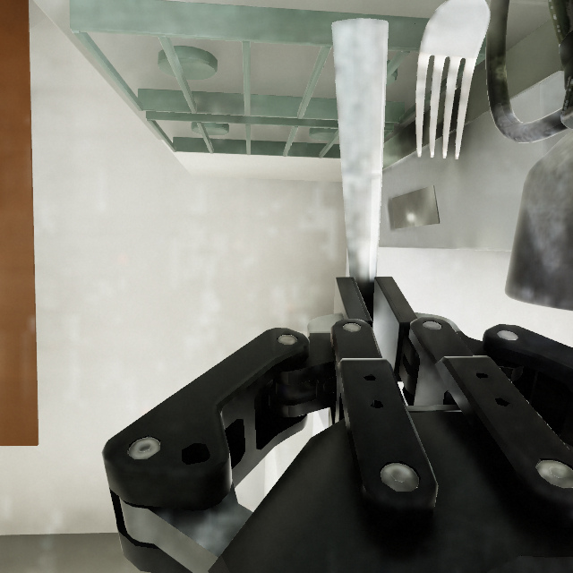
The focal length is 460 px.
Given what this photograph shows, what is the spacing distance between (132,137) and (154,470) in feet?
6.494

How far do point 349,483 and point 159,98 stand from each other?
827mm

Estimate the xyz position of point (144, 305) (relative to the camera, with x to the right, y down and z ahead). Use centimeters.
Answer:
(-59.3, 8.0, 192.2)

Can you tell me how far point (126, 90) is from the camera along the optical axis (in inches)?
27.14

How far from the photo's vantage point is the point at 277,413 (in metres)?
0.124

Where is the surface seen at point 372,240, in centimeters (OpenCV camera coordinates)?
(3.1, -1.7, 16.6)

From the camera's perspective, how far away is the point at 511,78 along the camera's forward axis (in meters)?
0.588

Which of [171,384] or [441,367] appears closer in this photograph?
[441,367]

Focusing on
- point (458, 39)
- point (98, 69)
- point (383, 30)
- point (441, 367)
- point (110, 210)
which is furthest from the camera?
point (110, 210)

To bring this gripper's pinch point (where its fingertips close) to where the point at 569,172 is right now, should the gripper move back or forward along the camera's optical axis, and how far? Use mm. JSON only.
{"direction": "forward", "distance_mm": 56}

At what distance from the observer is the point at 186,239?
6.268ft

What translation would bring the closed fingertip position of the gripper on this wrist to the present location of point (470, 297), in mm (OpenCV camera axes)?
(315, 15, 684)

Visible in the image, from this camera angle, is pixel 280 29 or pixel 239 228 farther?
pixel 239 228

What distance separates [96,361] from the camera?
1.928m

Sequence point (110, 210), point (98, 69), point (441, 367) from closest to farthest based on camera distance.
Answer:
point (441, 367)
point (98, 69)
point (110, 210)

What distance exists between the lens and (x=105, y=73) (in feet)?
2.378

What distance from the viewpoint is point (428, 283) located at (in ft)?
3.481

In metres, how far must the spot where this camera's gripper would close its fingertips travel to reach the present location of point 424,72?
0.114

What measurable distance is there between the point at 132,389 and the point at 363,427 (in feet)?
6.643

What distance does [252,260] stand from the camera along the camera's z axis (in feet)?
6.364

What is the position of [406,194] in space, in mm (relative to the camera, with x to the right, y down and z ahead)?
(242, -186, 932)

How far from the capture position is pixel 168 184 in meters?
1.884

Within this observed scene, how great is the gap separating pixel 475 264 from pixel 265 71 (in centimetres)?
49.5

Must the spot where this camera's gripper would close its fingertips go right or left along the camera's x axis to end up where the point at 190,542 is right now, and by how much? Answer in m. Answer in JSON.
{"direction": "left", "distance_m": 0.044}

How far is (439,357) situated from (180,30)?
1.678ft

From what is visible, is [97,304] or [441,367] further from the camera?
[97,304]

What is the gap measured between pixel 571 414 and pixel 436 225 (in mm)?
733
